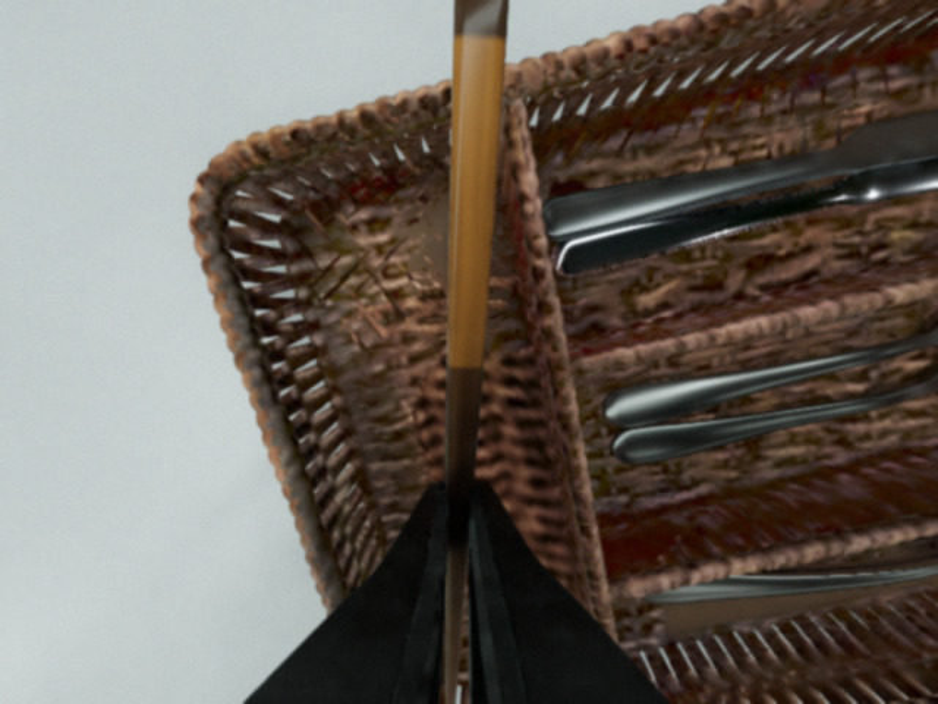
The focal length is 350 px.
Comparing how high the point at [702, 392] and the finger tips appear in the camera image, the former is higher.
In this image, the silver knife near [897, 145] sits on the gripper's right.
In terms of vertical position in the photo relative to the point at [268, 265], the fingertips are further down.
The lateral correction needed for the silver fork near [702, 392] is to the right.
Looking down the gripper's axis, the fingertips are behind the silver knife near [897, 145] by 7 cm.
